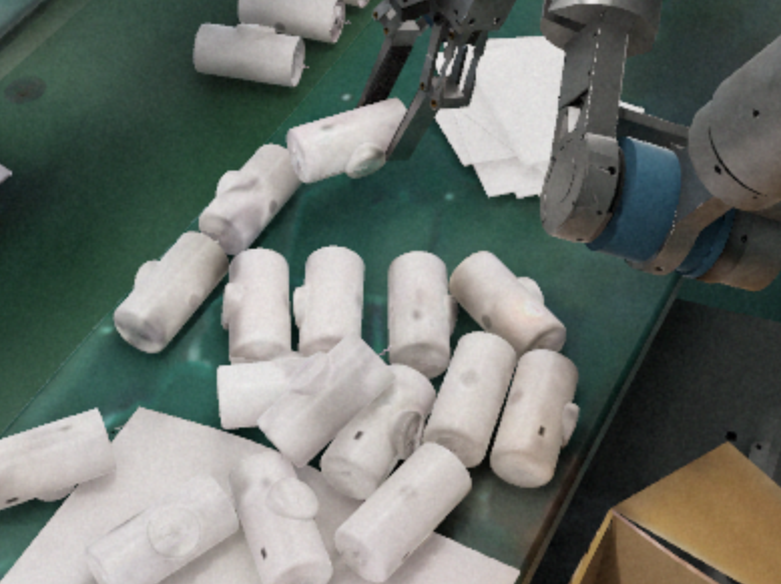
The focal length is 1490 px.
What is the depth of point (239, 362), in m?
1.09
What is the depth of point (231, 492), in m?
1.00
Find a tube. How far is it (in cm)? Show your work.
Location: (332, 137)
Opposite edges: (341, 112), (360, 176)
Size in pixels = √((360 − 341)² + (176 − 112)²) = 67 px
Physical size ≈ 5.2 cm
Depth = focal length × physical size / size in pixels = 1490 × 5.2 / 67 = 115.6 cm
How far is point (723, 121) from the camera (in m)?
0.76
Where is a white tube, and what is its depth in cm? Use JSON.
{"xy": [292, 13], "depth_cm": 137.6}
